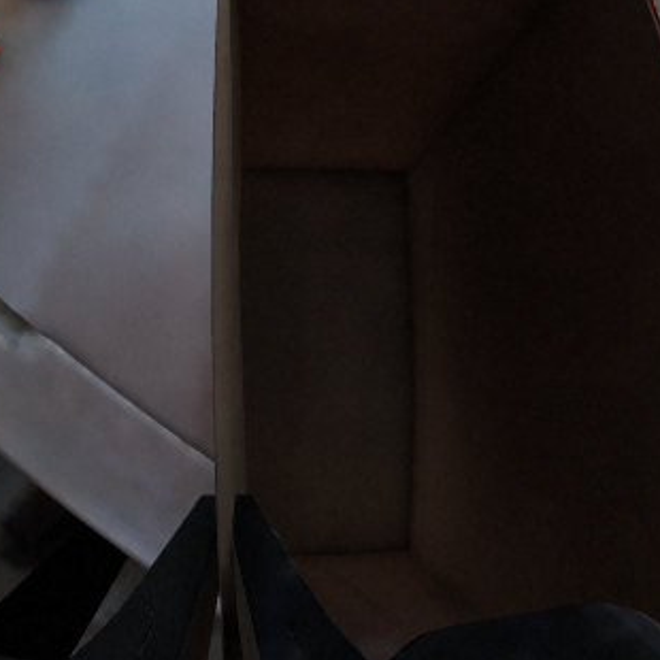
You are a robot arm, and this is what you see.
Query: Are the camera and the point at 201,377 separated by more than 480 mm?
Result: No.
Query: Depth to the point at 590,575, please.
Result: 148 mm.
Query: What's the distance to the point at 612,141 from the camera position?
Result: 135 mm.
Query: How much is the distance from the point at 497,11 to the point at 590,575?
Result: 173 mm.
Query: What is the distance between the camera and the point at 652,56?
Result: 113 mm.
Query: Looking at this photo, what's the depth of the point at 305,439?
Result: 304 mm.
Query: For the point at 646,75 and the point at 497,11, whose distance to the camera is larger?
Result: The point at 497,11.
